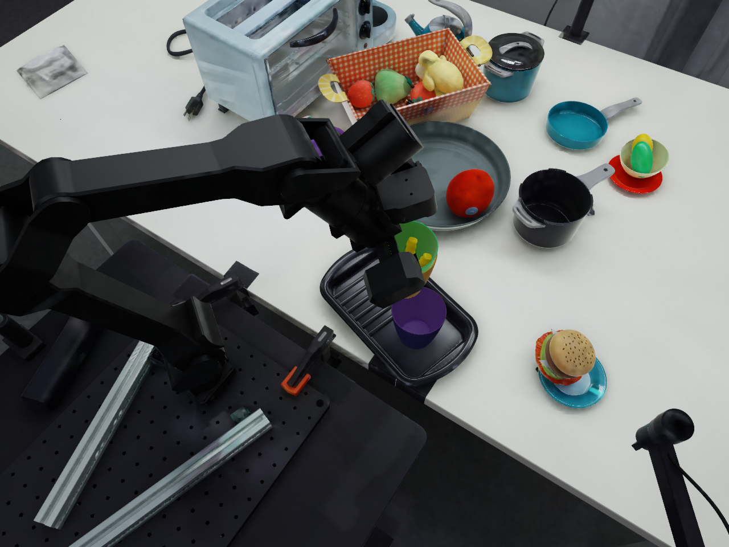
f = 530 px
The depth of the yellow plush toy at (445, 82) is 1.011 meters.
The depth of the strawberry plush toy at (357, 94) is 1.052 meters.
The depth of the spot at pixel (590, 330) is 0.829 meters.
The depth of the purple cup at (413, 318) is 0.835 meters.
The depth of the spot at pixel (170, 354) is 0.619 meters.
